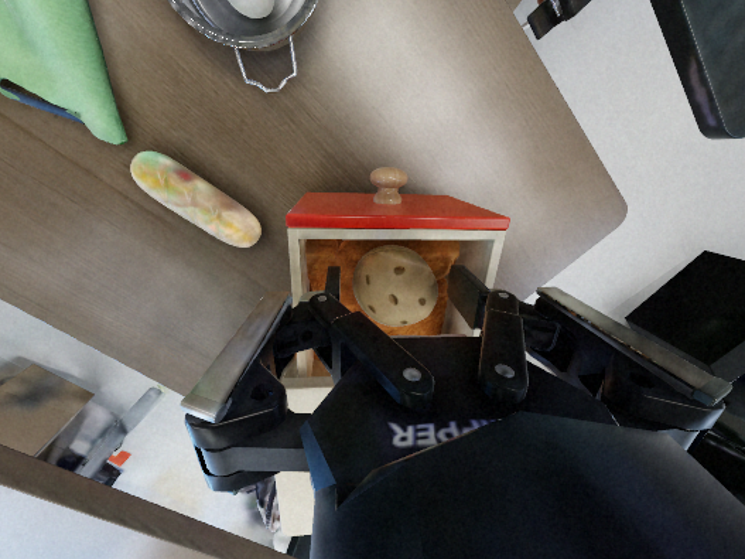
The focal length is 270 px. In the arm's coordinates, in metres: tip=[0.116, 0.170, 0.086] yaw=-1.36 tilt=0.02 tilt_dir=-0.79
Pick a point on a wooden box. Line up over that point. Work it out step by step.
Wooden box: pixel (386, 204)
Going straight down, the gripper lands at: (390, 268)
Offset right in the picture: about -0.005 m
Offset up in the picture: about 0.043 m
Picture right, in the arm's axes = (cos(yaw), sin(yaw)) = (cos(-1.36), sin(-1.36)) = (0.209, -0.978)
Picture up, in the arm's axes = (-sin(yaw), cos(yaw)) = (0.978, 0.209)
Move = offset right * picture right + offset up * picture up = -0.005 * (0.209, -0.978) + 0.043 * (0.978, 0.209) = (0.041, 0.014) m
New position = tip + move = (0.116, 0.170) + (0.041, 0.014) = (0.157, 0.184) m
Distance to move = sqrt(0.041^2 + 0.014^2) = 0.043 m
Lined up already (within 0.02 m)? 0.043 >= 0.02, so no
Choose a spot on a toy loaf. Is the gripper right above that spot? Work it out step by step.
Toy loaf: pixel (171, 177)
Going straight down, the gripper lands at: (390, 268)
Offset right in the picture: about -0.153 m
Offset up in the picture: about 0.054 m
Picture right, in the arm's axes = (cos(yaw), sin(yaw)) = (cos(-1.36), sin(-1.36)) = (0.209, -0.978)
Picture up, in the arm's axes = (-sin(yaw), cos(yaw)) = (0.978, 0.209)
Move = offset right * picture right + offset up * picture up = -0.153 * (0.209, -0.978) + 0.054 * (0.978, 0.209) = (0.021, 0.161) m
New position = tip + move = (0.116, 0.170) + (0.021, 0.161) = (0.137, 0.331) m
Distance to move = sqrt(0.021^2 + 0.161^2) = 0.162 m
Lined up (within 0.02 m)? 0.162 >= 0.02, so no
